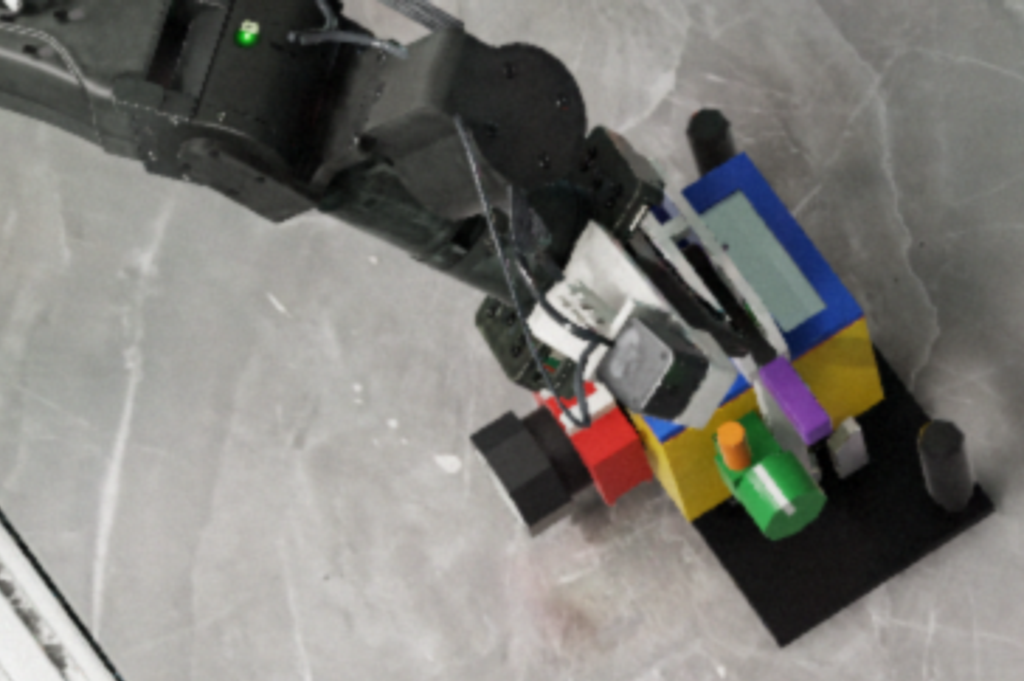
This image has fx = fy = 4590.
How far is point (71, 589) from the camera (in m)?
2.227
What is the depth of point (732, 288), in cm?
205.7
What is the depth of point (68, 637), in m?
2.215
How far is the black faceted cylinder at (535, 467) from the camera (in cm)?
210.4
